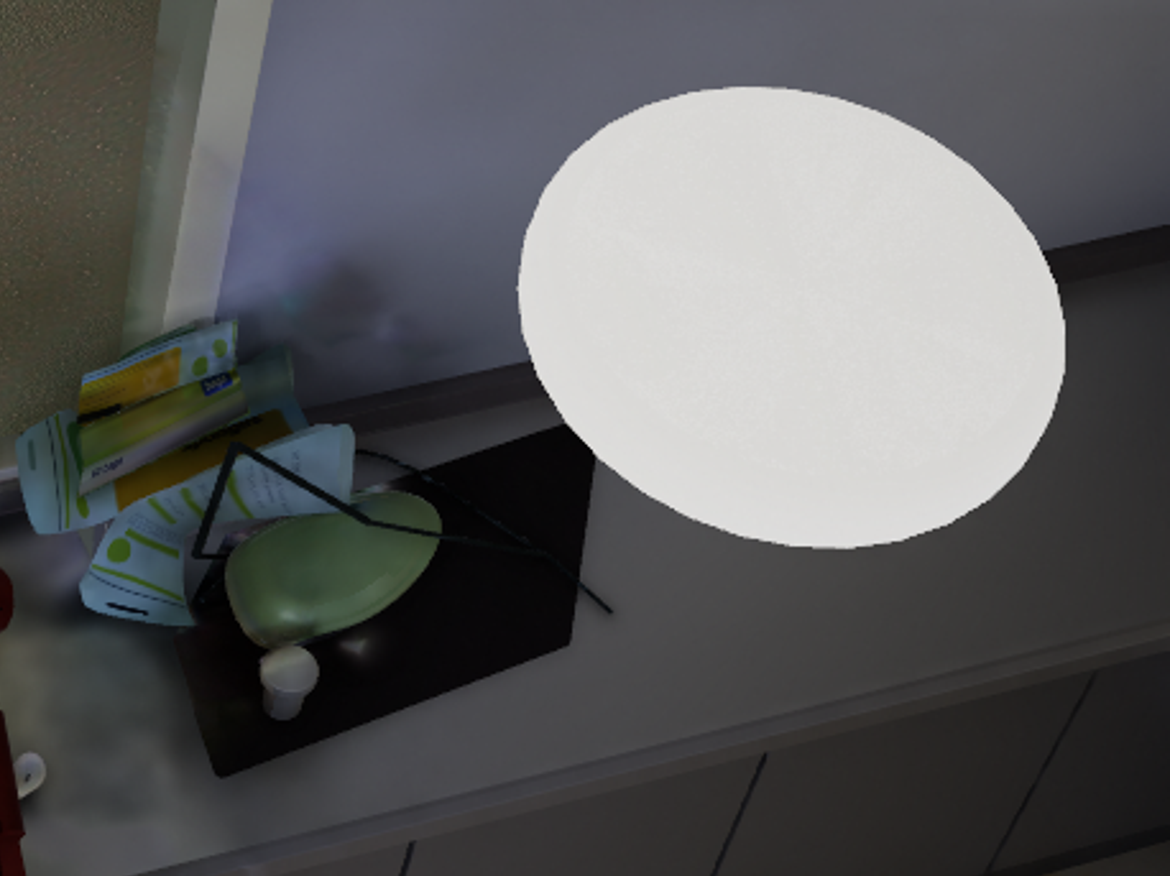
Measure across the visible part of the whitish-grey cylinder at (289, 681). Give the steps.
Physical size ~ 8.4 cm
Edge pixels: (289, 643), (289, 719)
Apparent size = 719 - 643 = 76 px
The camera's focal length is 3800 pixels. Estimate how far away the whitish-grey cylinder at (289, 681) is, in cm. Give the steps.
Distance from the camera = focal length * physical size / apparent size = 3800 * 8.4 / 76 = 420.0 cm
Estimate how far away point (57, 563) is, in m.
4.06
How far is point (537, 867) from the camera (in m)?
4.29
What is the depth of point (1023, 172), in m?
4.31
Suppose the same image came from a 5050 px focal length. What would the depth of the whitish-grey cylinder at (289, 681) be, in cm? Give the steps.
Distance from the camera = focal length * physical size / apparent size = 5050 * 8.4 / 76 = 558.2 cm
